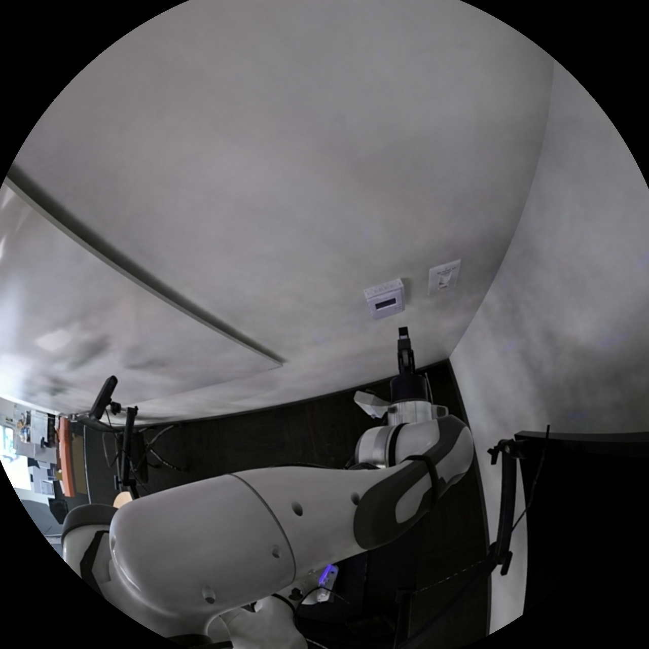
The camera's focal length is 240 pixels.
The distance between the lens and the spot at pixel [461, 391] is 121.0 cm.
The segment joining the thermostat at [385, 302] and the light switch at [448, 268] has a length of 16.3 cm.
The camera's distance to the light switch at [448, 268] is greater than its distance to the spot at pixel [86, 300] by 17.8 cm.
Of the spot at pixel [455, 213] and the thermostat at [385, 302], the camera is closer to the spot at pixel [455, 213].
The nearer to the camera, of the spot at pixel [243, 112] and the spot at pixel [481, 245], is the spot at pixel [243, 112].
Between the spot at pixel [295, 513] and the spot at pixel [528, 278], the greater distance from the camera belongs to the spot at pixel [528, 278].
